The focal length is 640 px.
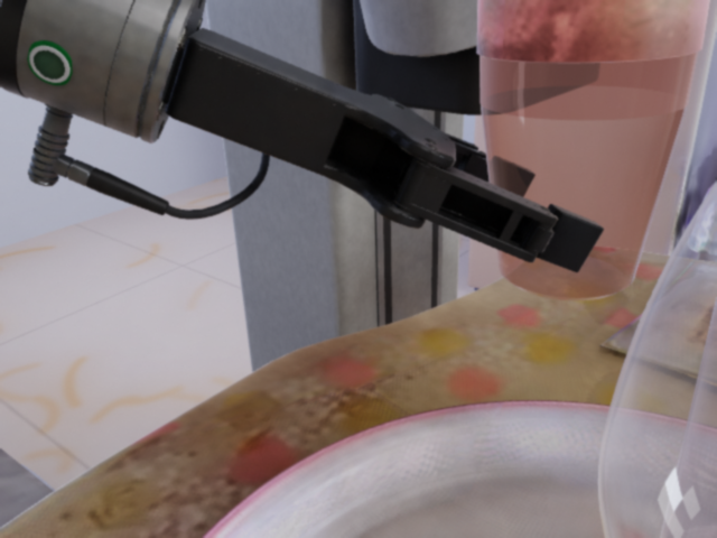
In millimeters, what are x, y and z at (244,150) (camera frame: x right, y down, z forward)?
(-103, -107, 581)

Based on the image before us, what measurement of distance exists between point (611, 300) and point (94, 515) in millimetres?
357

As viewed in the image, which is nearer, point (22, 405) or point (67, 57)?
point (67, 57)

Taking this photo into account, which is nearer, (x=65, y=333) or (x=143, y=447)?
(x=143, y=447)

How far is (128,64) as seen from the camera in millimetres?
191

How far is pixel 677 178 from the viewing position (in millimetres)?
1602

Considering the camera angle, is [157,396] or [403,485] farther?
[157,396]

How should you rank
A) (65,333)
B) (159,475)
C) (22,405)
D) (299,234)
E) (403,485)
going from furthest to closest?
(65,333) > (22,405) > (299,234) > (159,475) > (403,485)

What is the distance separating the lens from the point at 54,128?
220mm

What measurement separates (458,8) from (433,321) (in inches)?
7.89

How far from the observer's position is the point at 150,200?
235 millimetres

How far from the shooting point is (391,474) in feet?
0.952

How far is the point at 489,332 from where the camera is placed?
0.428 meters

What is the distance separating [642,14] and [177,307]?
202.8cm

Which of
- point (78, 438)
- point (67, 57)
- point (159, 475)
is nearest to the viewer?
point (67, 57)

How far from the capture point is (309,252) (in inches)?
22.44

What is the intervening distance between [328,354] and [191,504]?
13.7 centimetres

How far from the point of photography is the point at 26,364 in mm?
1816

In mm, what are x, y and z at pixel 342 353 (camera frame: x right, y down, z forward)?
(-10, 54, 411)

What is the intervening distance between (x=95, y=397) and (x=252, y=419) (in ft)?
4.840

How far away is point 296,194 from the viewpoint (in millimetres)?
555

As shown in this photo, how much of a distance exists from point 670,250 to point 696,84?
422 millimetres

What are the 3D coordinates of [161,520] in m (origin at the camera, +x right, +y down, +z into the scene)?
(-0.089, 0.114, 0.291)
